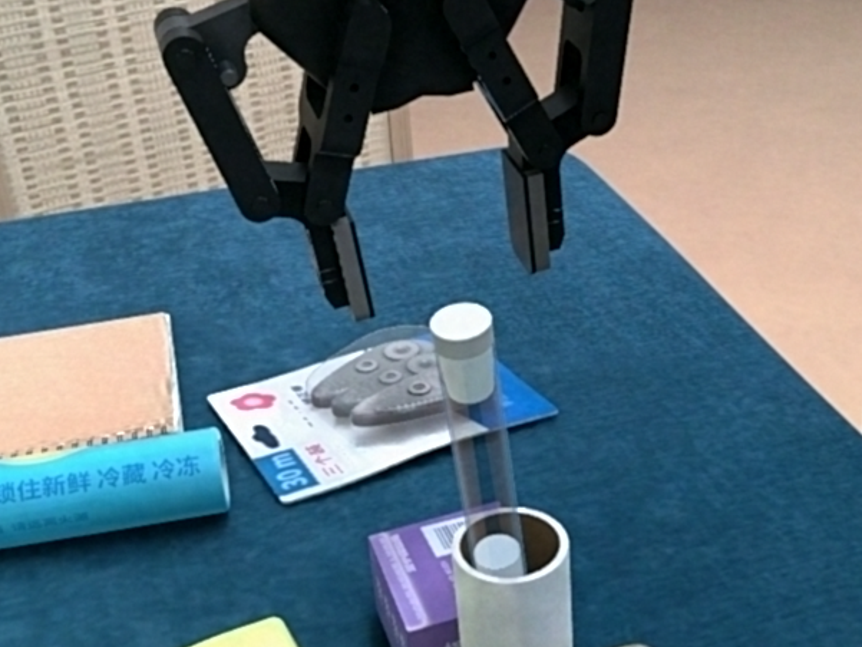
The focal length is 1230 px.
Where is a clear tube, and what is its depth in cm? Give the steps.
Position in the image: (465, 405)
Edge pixels: (454, 466), (510, 458)
Apparent size = √((510 − 454)² + (466 − 458)²) = 57 px
True size ≈ 2.0 cm
Depth = focal length × true size / apparent size = 1230 × 2.0 / 57 = 43.2 cm
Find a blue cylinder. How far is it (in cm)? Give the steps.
Position in the image: (165, 478)
Edge pixels: (82, 447), (95, 533)
Apparent size = √((95 − 82)² + (533 − 447)²) = 87 px
True size ≈ 4.5 cm
Depth = focal length × true size / apparent size = 1230 × 4.5 / 87 = 63.6 cm
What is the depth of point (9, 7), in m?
1.215
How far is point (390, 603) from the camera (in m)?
0.546
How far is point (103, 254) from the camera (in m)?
0.947
